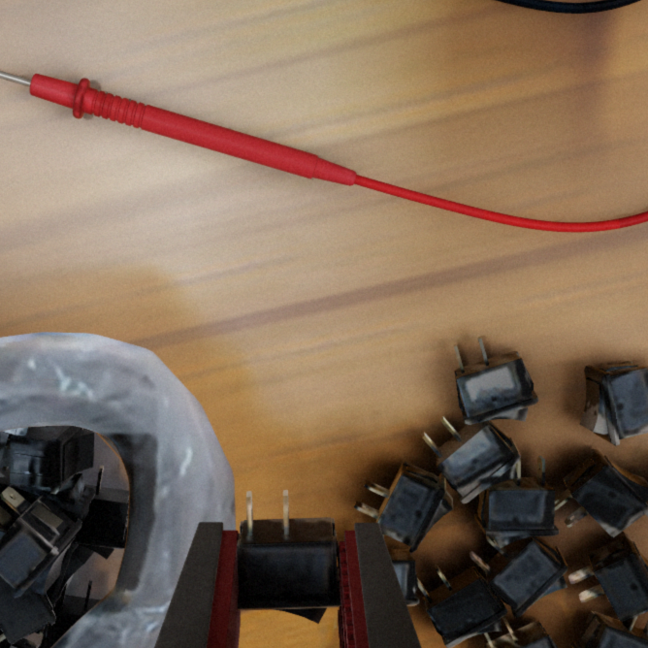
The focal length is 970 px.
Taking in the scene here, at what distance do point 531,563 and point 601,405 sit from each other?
1.95 inches

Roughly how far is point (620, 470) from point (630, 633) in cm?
5.0

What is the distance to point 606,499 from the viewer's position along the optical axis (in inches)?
10.79

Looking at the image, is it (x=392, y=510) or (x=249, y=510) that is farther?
(x=392, y=510)

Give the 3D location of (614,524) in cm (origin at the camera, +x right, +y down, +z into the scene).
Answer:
(8.2, 5.7, 27.6)

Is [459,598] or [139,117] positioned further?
[459,598]

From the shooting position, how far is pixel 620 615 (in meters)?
0.28

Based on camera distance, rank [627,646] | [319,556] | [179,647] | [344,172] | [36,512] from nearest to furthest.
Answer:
1. [179,647]
2. [319,556]
3. [36,512]
4. [344,172]
5. [627,646]

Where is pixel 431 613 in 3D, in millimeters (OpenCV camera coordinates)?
(31, 84, 279)

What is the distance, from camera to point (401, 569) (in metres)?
0.28

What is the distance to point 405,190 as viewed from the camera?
0.27m

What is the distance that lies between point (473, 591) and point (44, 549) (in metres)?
0.12

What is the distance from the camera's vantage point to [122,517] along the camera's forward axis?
26.8cm

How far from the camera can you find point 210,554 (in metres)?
0.17

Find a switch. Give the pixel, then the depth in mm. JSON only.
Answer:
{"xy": [280, 567], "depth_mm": 180}

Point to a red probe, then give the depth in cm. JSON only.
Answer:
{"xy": [151, 114], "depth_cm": 25.6}

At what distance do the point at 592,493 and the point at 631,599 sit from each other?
0.116ft

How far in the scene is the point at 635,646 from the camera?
0.931ft

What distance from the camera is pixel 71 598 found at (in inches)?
11.08
